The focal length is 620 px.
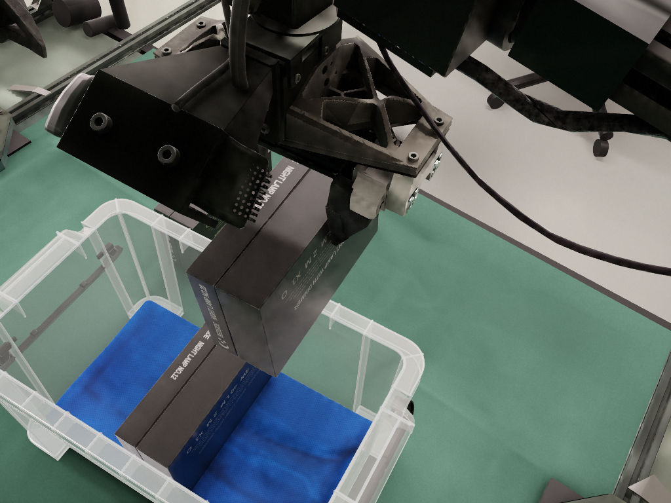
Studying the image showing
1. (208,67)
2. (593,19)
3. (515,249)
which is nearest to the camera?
(593,19)

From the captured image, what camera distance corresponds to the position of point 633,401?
2.083ft

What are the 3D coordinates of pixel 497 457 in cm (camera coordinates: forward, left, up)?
(59.2, -15.5, -19.7)

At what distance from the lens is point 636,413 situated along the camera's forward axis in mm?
627

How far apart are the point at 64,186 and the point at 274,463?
0.450 meters

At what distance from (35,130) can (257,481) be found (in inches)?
22.63

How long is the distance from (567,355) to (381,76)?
0.464 metres

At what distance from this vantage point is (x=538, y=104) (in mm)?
212

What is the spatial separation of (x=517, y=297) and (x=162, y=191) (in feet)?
1.866

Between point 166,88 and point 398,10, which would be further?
point 166,88

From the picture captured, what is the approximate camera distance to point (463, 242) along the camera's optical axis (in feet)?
2.468

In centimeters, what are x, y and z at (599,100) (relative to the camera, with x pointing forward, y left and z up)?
(18.7, -8.0, 4.6)

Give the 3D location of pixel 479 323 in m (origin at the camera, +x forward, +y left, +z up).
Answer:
(0.683, -0.159, -0.079)

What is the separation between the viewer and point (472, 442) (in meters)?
0.599

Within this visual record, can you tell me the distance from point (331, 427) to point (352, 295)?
0.554 feet

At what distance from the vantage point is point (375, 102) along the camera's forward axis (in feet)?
0.942

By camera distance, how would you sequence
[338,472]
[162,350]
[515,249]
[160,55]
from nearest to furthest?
[160,55] < [338,472] < [162,350] < [515,249]

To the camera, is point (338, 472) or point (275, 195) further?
point (338, 472)

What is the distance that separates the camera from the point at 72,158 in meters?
0.804

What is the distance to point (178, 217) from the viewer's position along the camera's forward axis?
0.638 metres

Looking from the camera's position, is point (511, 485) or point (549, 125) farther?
point (511, 485)

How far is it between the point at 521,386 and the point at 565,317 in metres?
0.107

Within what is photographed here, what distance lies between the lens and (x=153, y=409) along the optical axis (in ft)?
1.590
